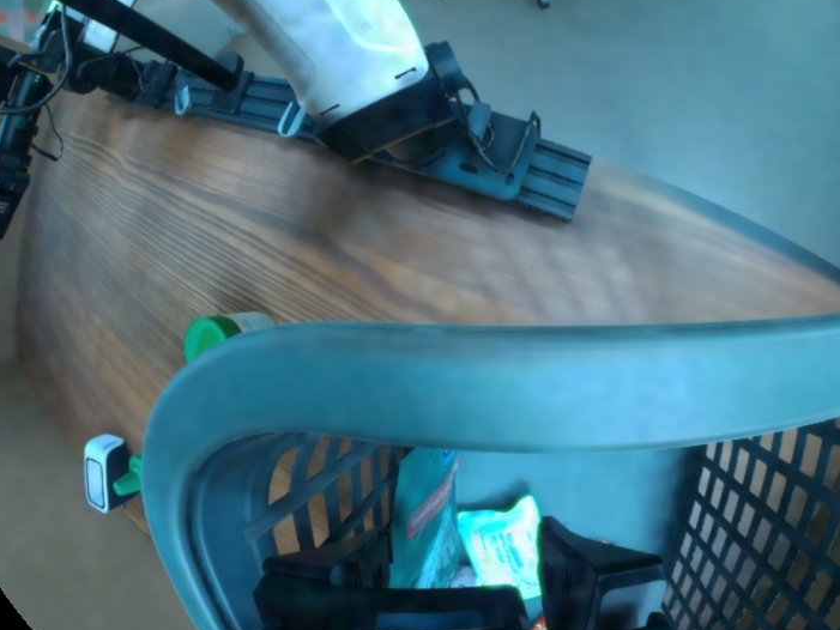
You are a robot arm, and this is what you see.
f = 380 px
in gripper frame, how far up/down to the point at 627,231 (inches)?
6.9 up
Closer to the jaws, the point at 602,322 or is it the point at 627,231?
point at 602,322
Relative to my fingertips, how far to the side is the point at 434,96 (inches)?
0.6 left
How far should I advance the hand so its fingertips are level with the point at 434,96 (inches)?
0.4
